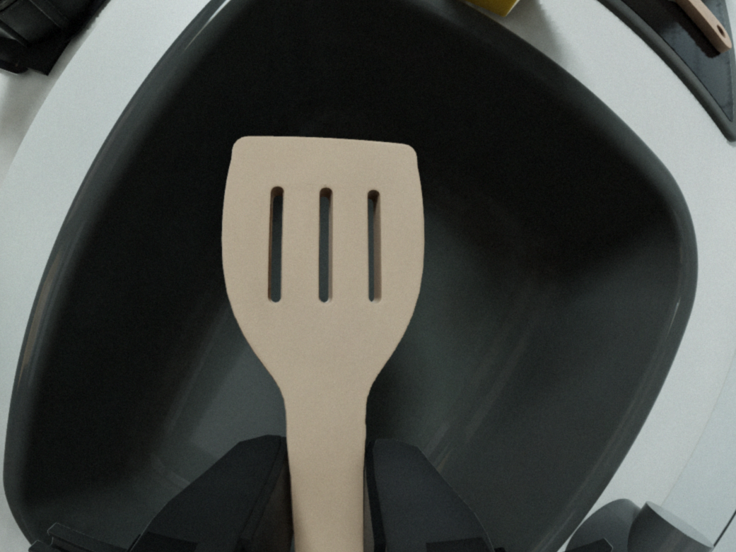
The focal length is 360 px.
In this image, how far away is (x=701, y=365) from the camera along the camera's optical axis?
9.2cm

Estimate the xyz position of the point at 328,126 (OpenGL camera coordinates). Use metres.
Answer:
(-0.015, 0.060, -0.134)

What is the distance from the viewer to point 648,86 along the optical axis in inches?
3.55

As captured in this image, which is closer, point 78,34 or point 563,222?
point 563,222

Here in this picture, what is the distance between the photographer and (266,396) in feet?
0.440

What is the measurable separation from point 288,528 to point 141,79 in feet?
0.388

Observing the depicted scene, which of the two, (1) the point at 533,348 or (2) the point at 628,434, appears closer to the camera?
(2) the point at 628,434

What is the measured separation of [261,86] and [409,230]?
74mm

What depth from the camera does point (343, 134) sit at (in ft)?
0.445

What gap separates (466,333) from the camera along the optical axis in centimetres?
14.2

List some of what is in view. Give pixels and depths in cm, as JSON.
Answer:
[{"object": "wooden spatula", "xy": [338, 371], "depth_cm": 6.7}]

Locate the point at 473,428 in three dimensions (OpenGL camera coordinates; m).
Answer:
(0.044, -0.063, -0.136)

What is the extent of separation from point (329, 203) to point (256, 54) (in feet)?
0.199

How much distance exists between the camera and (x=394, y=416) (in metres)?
0.139

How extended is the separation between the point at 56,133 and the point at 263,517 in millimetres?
114

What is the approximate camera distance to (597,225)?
115 millimetres

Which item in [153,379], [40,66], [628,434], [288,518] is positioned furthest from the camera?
[40,66]

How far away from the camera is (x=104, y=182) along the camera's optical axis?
0.229ft
